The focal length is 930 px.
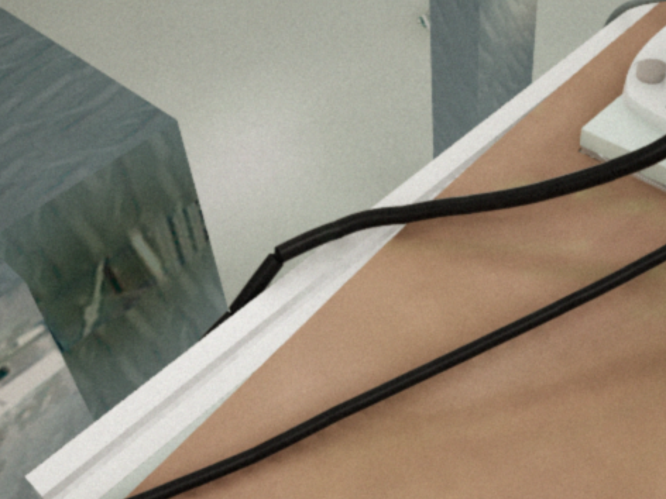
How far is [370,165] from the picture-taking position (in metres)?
1.661

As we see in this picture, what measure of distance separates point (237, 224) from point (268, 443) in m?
1.202

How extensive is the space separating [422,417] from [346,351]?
0.051m

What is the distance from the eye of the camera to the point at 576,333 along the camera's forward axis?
43.6 centimetres

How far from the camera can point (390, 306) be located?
458 millimetres

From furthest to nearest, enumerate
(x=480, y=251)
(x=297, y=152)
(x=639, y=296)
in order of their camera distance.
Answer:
(x=297, y=152), (x=480, y=251), (x=639, y=296)

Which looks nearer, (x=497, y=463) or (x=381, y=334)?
(x=497, y=463)

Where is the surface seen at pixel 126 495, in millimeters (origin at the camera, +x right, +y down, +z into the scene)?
(-89, 106, 402)

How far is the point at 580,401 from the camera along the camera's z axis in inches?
16.15

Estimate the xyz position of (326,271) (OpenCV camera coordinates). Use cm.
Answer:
(-0.3, 1.1, 48.7)

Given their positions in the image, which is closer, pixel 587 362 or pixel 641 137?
pixel 587 362

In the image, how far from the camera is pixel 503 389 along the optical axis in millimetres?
418

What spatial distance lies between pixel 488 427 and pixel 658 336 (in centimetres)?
9.4

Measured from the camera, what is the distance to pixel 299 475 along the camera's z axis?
1.304 ft

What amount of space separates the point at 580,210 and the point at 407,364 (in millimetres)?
134

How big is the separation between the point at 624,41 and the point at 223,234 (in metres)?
1.057

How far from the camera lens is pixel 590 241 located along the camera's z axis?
1.558ft

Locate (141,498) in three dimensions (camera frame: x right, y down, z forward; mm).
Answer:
(-80, 104, 389)

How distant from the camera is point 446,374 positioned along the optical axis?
427 millimetres

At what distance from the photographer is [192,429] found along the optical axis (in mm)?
422

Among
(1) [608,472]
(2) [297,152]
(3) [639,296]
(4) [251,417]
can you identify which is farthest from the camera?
(2) [297,152]

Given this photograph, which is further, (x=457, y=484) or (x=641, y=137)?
(x=641, y=137)

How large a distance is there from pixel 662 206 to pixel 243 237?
1.125 m
